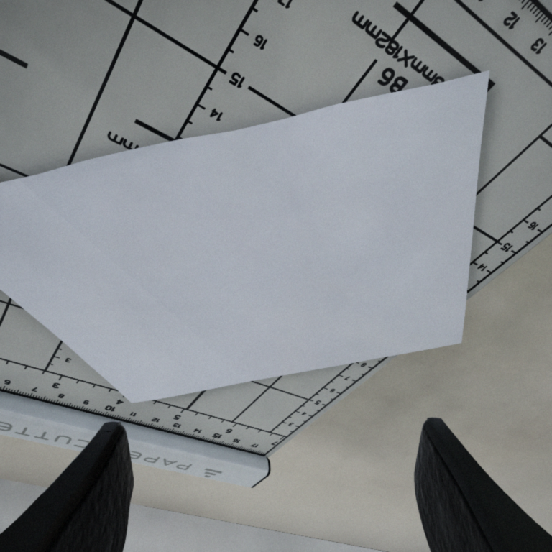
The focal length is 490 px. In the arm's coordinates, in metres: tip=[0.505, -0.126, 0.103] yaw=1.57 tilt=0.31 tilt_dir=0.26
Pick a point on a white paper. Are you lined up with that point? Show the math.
White paper: pixel (304, 284)
Where the gripper would land: (262, 317)
Gap right in the image ≈ 0.013 m
Gap up in the image ≈ 0.014 m
Image right, in the arm's axes = (cos(yaw), sin(yaw)) = (cos(1.57), sin(1.57)) = (0.001, 1.000)
Image up, in the arm's axes = (-sin(yaw), cos(yaw)) = (-1.000, 0.001)
Move = gap right · image right + gap up · image up = 0.013 · (0.001, 1.000) + 0.014 · (-1.000, 0.001) = (-0.014, 0.013) m
Target = tip + move = (0.505, -0.126) + (-0.014, 0.013) = (0.491, -0.113) m
Distance to move = √((-0.014)² + 0.013²) = 0.019 m
Lined up (within 0.02 m)? 0.019 < 0.02, so yes
